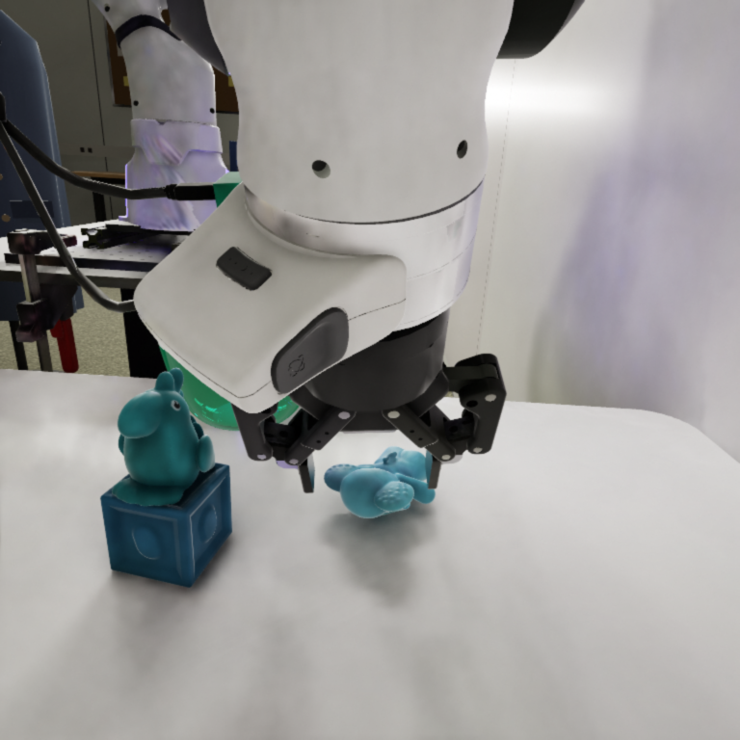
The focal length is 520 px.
What distance separates the light blue toy near (361, 492) from the camera in cm? 35.6
what is distance of the blue block near (187, 537) to the camera
In cm, please. 29.4
Depth of the spot at (535, 106) minus depth of the spot at (61, 435) in cm? 80.5
What's the depth to the teal toy near (173, 457) in cm? 29.3
Which of the spot at (317, 202) and the spot at (559, 409) is the camera farther from? spot at (559, 409)
Measure how far the spot at (514, 143) and the teal toy near (173, 457) are from each other. In cm, please. 145.2
Tell me how far into the scene the spot at (514, 143) sits, measured from the camera. In cm, please. 146.3
